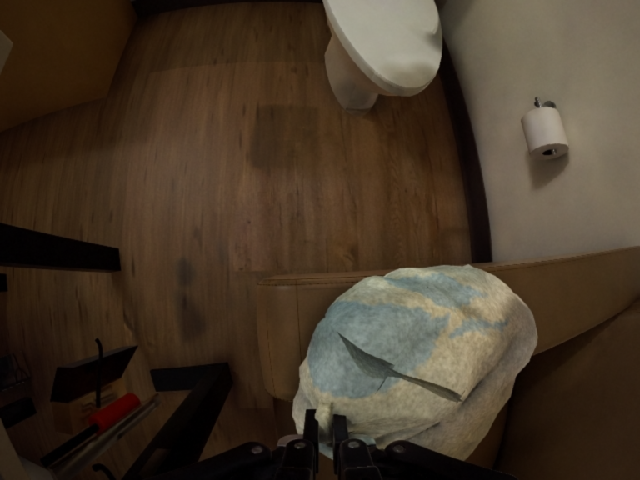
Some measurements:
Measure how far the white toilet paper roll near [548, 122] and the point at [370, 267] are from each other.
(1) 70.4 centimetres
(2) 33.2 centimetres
1
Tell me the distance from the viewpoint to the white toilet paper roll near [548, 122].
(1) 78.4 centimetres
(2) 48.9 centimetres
2
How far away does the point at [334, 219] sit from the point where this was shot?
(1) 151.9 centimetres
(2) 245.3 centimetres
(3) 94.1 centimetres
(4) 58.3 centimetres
3
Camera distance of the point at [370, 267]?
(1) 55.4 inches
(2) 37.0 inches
2
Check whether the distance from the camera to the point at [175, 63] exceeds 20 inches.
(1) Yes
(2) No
1
